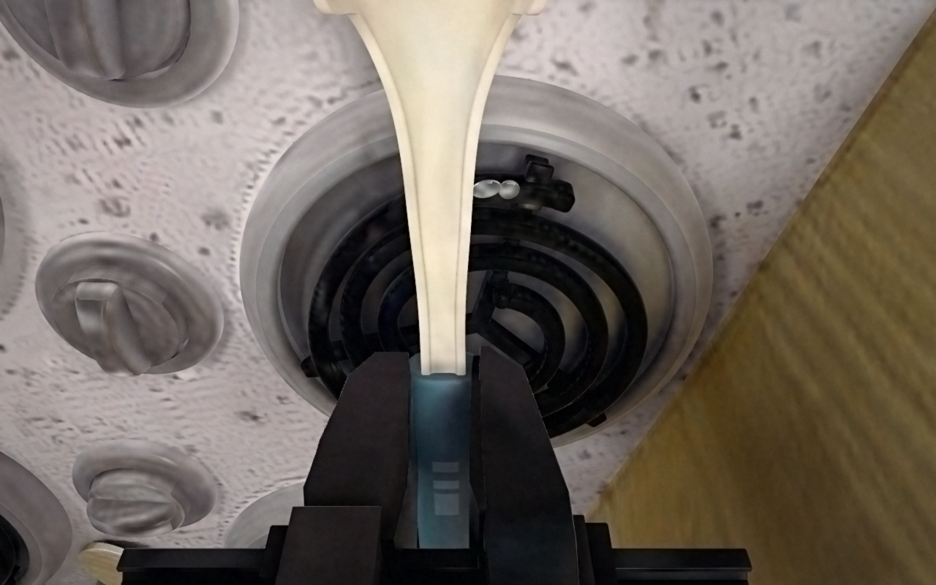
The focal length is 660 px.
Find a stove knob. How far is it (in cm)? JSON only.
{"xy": [112, 317], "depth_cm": 18.5}
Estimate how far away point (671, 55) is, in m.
0.156
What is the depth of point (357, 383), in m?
0.120
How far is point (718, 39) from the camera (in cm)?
15.3
